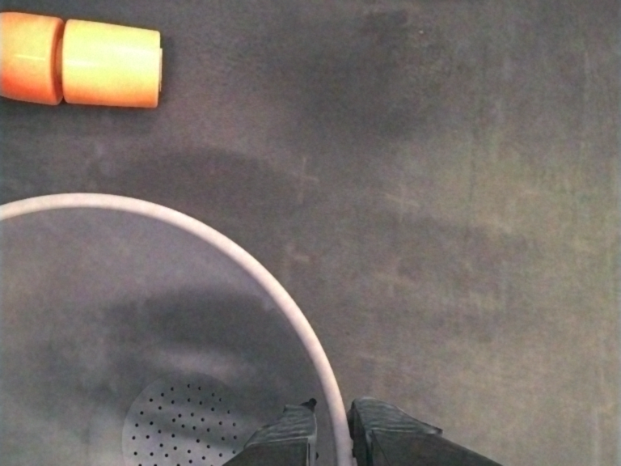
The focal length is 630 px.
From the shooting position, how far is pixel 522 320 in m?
0.32

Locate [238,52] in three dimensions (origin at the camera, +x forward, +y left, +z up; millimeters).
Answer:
(321, 37, 91)

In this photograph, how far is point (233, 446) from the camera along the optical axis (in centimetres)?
23.1

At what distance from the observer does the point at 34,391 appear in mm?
216

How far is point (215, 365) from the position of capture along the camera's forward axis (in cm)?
23.9

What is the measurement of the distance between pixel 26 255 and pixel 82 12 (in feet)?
0.60

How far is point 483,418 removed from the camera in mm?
300

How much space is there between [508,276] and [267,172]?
132mm

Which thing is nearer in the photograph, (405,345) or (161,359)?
(161,359)

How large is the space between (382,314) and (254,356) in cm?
8.8

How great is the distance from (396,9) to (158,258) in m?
0.23

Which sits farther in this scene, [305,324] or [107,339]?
[107,339]

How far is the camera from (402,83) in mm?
336

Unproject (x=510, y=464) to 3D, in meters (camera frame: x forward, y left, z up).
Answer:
(0.297, -0.094, -0.109)

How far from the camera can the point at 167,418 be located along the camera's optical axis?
9.26 inches

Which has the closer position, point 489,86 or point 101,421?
point 101,421

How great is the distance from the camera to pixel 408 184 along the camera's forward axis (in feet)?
1.06

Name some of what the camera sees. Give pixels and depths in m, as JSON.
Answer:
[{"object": "carrot", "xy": [38, 56], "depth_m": 0.260}]
